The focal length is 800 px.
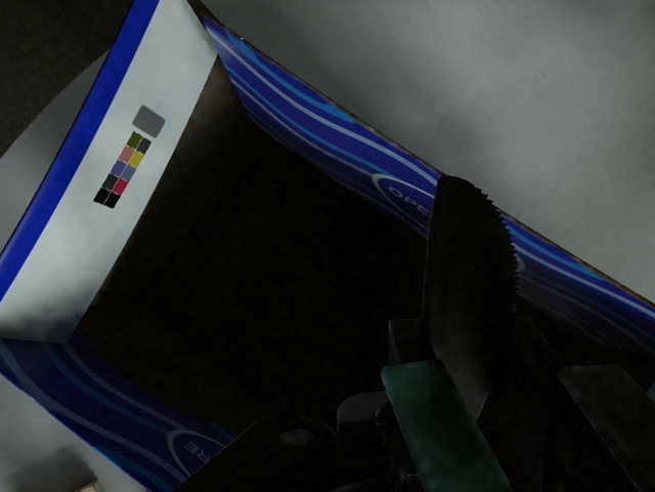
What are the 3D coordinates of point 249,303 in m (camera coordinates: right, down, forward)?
(-0.050, 0.037, 0.516)

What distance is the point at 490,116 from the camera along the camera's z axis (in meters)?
0.519

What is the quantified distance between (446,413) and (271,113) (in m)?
0.280

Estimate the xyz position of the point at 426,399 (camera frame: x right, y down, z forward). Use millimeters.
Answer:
(14, 21, 111)

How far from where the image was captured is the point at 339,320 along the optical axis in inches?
20.20

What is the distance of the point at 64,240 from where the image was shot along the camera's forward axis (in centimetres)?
31.6

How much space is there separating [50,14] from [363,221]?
1.351 meters

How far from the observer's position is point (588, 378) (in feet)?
0.382

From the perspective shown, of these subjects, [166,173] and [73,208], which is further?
[166,173]

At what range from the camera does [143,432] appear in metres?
0.327

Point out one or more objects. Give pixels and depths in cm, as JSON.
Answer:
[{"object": "black knife", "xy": [466, 242], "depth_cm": 13.6}]

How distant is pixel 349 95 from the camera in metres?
0.523

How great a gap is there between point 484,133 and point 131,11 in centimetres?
28.4

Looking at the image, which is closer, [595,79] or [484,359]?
[484,359]

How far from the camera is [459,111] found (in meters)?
0.519

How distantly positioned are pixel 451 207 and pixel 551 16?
436 mm

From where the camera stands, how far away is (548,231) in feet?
1.684

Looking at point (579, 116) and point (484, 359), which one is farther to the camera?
point (579, 116)
